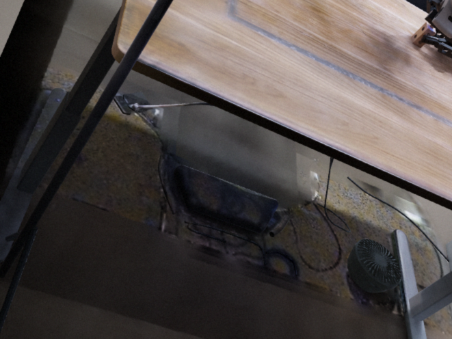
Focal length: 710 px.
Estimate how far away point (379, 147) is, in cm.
152.7
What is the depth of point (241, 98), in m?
1.36
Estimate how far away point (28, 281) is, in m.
1.86
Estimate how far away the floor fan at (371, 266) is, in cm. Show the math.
Physical size ≈ 19.9 cm
Opposite edges: (352, 247), (393, 288)
Size in the image = sqrt((393 - 352)^2 + (288 - 247)^2) = 58 px
Distance = focal length * physical size / size in the image = 710 * 19.9 / 58 = 243.6 cm
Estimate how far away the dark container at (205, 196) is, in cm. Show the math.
Physical size ≈ 34.9 cm
Opposite edges: (177, 183), (271, 218)
Size in the image = sqrt((271 - 177)^2 + (218 - 183)^2) = 100 px
Distance = focal length * physical size / size in the image = 710 * 34.9 / 100 = 247.8 cm
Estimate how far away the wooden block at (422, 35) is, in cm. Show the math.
Physical size ≈ 6.3 cm
Opposite edges: (414, 44), (430, 28)
Size in the image = sqrt((430 - 414)^2 + (44 - 28)^2) = 23 px
Distance = focal length * physical size / size in the image = 710 * 6.3 / 23 = 194.5 cm
